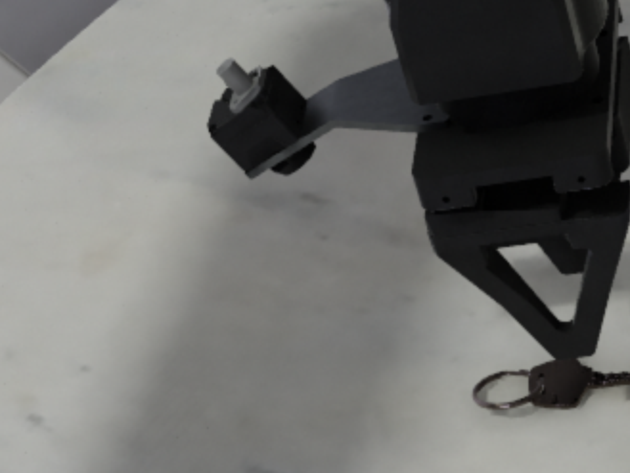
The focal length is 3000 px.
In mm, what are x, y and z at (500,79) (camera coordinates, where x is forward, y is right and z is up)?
(963, 60, 50)

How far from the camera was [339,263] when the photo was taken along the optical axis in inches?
46.65

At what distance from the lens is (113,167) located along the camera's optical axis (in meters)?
1.283

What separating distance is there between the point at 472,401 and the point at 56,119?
0.309 metres

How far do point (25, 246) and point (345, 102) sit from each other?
0.888ft

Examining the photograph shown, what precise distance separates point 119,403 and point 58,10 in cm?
97.7

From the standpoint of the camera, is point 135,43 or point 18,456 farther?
point 135,43

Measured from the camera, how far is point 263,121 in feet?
3.330

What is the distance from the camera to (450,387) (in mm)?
1104

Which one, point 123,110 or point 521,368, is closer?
point 521,368

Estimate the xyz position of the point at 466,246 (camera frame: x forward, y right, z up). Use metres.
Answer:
(0.994, 0.050, -0.003)

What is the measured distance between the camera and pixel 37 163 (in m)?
1.300

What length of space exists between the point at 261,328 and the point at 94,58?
24.3 centimetres

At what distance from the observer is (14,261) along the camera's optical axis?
1.243 m

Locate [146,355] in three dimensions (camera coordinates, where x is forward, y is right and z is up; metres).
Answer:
(1.167, -0.066, -0.046)

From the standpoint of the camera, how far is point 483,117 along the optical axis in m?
0.986

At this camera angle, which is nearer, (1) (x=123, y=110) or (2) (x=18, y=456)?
(2) (x=18, y=456)

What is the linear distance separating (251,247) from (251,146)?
0.624 ft

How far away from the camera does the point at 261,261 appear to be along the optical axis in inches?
47.22

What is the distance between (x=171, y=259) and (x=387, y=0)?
0.266m

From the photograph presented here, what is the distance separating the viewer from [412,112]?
1.002m
